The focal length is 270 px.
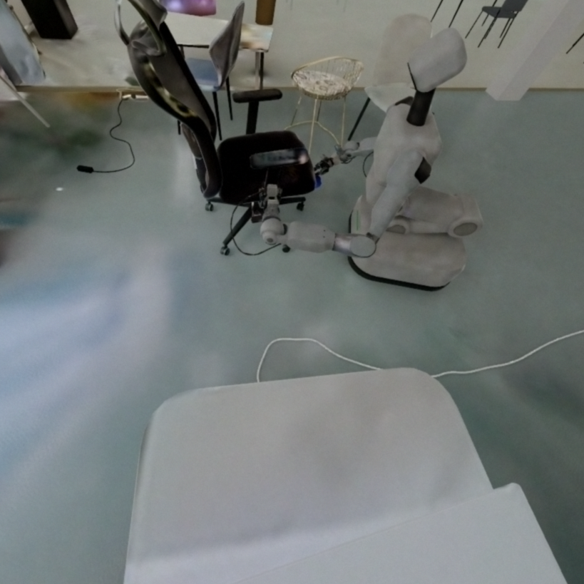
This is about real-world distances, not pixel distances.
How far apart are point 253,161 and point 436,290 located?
4.054ft

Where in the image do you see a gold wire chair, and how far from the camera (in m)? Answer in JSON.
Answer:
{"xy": [327, 98], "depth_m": 1.774}

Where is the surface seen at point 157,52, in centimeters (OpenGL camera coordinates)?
(-41.9, 74.7, -74.4)

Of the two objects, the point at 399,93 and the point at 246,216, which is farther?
the point at 399,93

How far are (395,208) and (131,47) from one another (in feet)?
3.466

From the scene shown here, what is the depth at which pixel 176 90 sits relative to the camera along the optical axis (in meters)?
0.965

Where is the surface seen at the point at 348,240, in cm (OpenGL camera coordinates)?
(21.0, 19.7, -101.5)

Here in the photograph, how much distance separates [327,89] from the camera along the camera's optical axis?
1.690 m

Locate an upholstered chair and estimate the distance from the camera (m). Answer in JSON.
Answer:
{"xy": [229, 48], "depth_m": 1.562}

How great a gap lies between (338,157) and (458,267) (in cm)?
94.4

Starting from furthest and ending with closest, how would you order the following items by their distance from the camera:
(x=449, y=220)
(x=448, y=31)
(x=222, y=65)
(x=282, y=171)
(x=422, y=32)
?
1. (x=422, y=32)
2. (x=222, y=65)
3. (x=449, y=220)
4. (x=282, y=171)
5. (x=448, y=31)

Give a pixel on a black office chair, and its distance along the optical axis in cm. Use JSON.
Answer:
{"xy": [163, 61], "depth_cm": 95.0}

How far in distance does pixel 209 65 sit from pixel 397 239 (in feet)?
6.192

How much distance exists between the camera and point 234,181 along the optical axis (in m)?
1.255

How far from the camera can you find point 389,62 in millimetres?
1816

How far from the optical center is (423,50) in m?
0.851

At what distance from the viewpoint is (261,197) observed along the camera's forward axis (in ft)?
3.705

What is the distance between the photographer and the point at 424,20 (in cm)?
171.1

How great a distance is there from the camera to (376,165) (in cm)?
118.2

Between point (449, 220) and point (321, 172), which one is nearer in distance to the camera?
point (449, 220)
